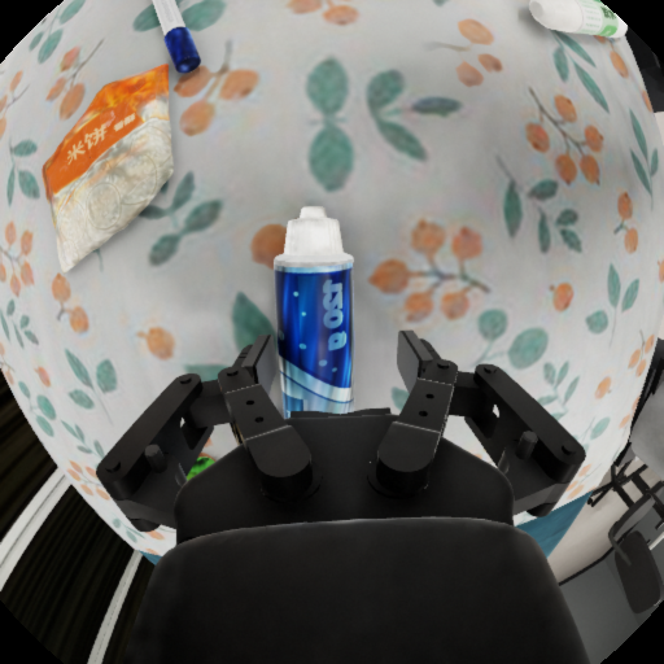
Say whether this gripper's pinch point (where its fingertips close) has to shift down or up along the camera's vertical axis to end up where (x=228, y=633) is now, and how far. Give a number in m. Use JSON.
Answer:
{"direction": "down", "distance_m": 0.017}

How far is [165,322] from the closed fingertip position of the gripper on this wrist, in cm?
10.9

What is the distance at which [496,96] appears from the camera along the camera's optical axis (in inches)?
4.55

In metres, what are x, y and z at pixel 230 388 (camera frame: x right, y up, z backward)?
(-0.036, -0.020, -0.098)

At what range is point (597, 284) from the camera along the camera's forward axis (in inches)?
6.19

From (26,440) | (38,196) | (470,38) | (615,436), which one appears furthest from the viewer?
(26,440)

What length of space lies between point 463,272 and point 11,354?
417 millimetres

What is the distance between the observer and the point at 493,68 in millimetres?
108

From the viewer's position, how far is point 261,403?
3.19 inches

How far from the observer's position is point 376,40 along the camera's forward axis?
10.6cm

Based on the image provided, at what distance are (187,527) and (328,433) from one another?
0.044 meters

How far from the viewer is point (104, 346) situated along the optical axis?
0.561 ft

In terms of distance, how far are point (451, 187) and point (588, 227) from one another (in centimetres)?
11.5

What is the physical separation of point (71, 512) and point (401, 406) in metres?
0.791

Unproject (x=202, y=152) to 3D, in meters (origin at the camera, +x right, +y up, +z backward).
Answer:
(-0.071, 0.099, -0.130)

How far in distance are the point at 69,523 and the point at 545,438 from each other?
858 millimetres

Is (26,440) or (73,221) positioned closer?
(73,221)

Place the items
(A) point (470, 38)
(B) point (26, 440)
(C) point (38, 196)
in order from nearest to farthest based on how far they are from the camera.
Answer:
(A) point (470, 38)
(C) point (38, 196)
(B) point (26, 440)

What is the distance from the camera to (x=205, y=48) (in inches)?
4.06

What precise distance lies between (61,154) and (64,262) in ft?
0.242

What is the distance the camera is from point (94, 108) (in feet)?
0.313

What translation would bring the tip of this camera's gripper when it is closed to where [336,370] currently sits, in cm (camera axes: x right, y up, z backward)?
(0.0, -0.9, 1.1)

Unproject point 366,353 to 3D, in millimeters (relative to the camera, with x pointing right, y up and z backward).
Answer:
(20, -13, -174)

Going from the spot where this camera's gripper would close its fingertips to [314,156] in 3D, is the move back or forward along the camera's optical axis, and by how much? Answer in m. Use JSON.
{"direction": "back", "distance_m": 0.020}

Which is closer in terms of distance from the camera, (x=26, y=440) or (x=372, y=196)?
(x=372, y=196)

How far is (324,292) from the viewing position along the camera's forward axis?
124 mm

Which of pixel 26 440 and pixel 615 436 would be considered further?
pixel 26 440
